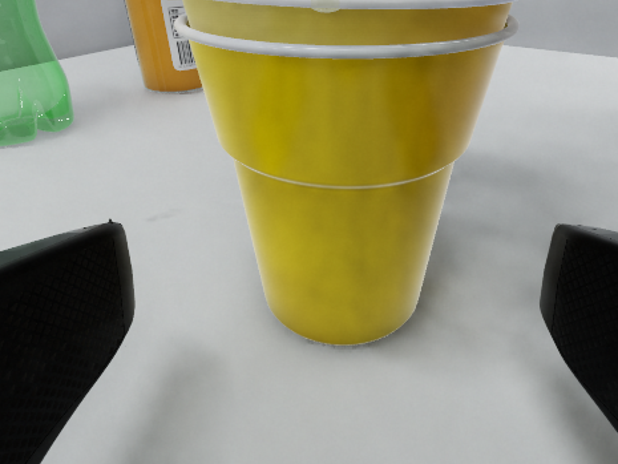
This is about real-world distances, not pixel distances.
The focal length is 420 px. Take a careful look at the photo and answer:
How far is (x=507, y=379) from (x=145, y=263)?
0.117 meters

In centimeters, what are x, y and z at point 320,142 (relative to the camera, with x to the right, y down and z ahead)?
(0.3, -1.7, 7.2)

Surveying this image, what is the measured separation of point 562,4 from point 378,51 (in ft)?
1.503

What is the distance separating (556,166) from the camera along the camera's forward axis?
0.647ft

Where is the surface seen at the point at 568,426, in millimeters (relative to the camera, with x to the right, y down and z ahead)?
(60, 43, 98)

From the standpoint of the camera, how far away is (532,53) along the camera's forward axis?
1.278 feet

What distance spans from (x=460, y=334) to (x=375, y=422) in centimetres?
3.6

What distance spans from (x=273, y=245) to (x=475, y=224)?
96 mm

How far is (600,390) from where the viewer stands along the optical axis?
0.072 meters

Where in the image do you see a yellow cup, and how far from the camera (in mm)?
(322,124), 70 mm

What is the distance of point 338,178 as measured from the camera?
7.7 centimetres

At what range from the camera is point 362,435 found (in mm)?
99

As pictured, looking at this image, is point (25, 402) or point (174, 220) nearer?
point (25, 402)

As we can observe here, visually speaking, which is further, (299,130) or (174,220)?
(174,220)

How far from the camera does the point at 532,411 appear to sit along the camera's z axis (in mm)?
101

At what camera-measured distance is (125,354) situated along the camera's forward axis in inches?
4.69

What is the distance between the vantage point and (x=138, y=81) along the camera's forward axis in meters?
0.330
